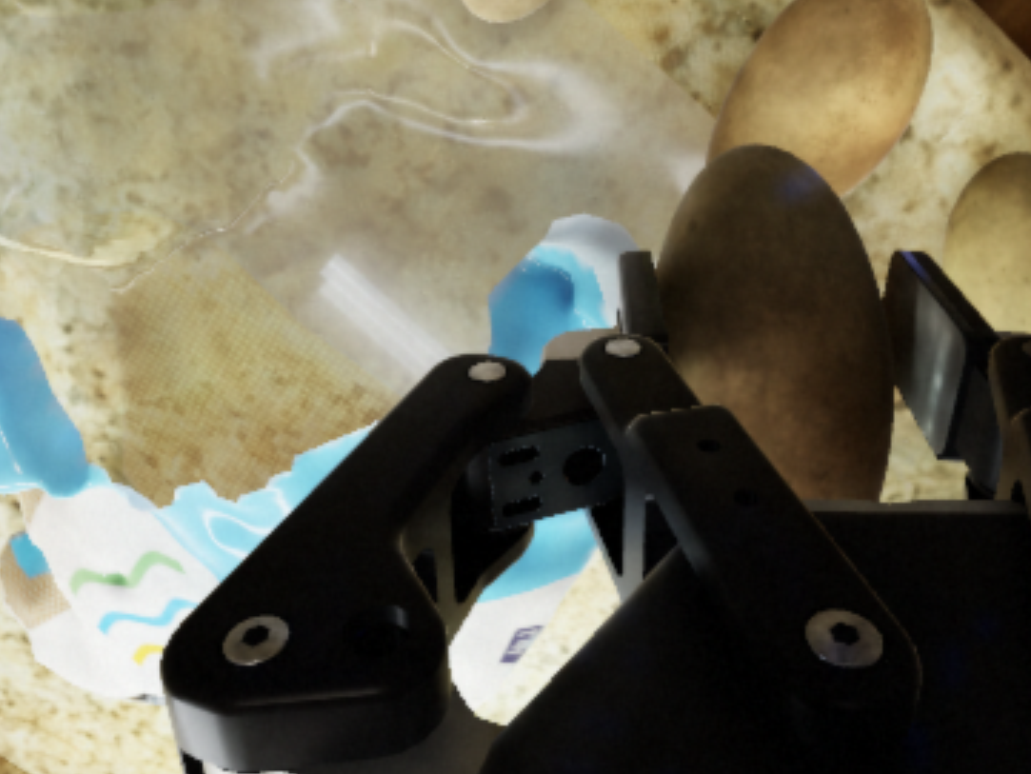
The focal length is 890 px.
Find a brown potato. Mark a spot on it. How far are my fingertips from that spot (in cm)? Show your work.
Where the fingertips would meet: at (765, 293), depth ≈ 16.9 cm
Brown potato: at (843, 98), depth ≈ 25.2 cm
Ahead = object depth − fingertip depth = 25.2 − 16.9 = 8.3 cm
Right of the fingertips ≈ 3.9 cm
Down from the fingertips ≈ -5.2 cm
Distance = √(ahead² + right² + down²) = √(8.3² + 3.9² + (-5.2)²) = 10.5 cm
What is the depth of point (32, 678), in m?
0.487
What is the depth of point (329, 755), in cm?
7.3
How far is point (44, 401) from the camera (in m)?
0.273
